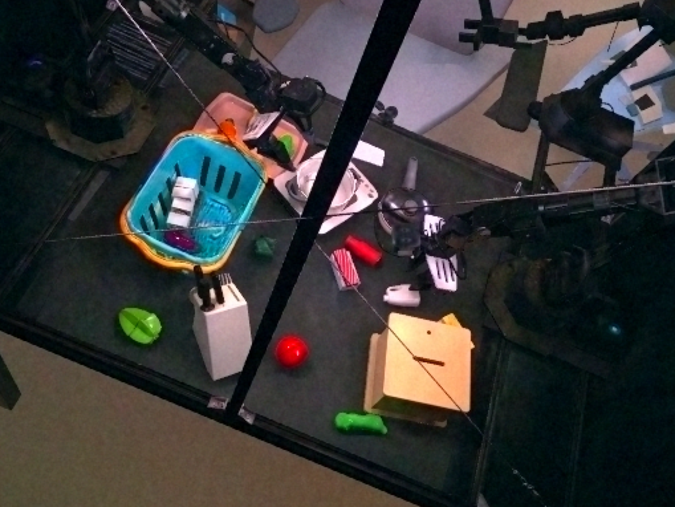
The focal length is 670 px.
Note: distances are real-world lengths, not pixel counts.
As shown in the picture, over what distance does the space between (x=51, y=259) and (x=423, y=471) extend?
750 mm

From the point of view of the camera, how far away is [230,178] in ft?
4.184

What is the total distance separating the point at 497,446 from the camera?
122.7 cm

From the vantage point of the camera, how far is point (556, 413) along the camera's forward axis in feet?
4.223

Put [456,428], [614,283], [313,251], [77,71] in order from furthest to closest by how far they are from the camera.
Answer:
[614,283] > [313,251] > [456,428] > [77,71]

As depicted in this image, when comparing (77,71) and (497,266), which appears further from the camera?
(497,266)

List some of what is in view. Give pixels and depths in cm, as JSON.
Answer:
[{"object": "white toy detergent jug", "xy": [402, 295], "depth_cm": 129.2}, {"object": "long green vegetable", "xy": [353, 422], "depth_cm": 114.8}, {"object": "green toy", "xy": [147, 323], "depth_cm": 113.5}]

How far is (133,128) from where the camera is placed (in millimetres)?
1312

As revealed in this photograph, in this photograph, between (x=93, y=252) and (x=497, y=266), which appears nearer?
(x=93, y=252)

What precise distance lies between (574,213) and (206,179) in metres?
0.696

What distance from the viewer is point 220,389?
114.8 cm

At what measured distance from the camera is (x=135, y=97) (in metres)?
1.349

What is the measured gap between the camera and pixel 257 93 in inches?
44.20

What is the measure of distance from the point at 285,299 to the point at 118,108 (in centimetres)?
70.9

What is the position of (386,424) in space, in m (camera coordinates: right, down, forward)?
(0.086, 0.299, 1.193)

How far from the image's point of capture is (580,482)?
47.79 inches

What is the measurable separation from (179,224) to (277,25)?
2.828 ft

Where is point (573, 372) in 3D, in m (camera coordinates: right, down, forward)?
(0.460, 0.231, 1.339)
